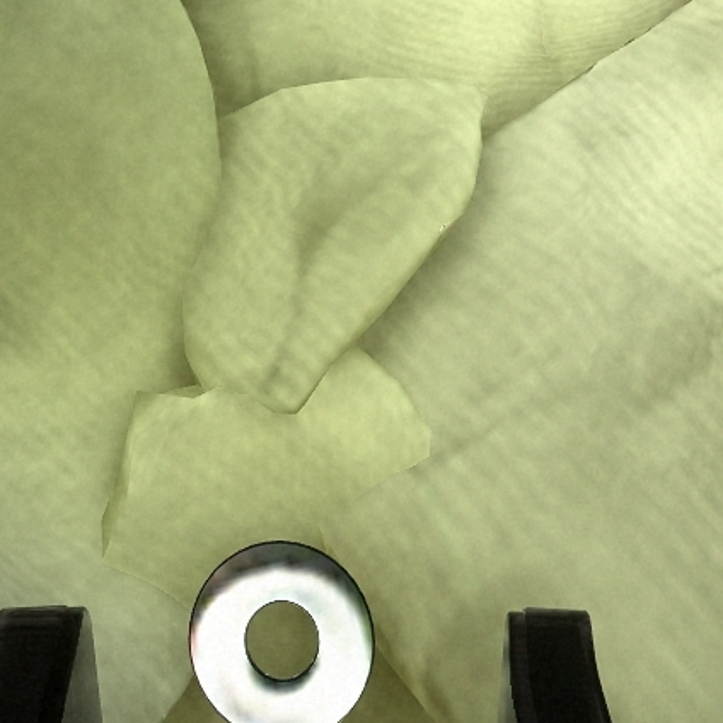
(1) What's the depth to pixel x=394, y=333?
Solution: 15.9 cm
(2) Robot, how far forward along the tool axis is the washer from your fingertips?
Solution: 3.0 cm
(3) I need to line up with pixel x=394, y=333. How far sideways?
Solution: Right 1.1 cm
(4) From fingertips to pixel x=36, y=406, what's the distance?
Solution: 6.0 cm
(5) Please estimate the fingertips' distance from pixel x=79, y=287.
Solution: 6.3 cm
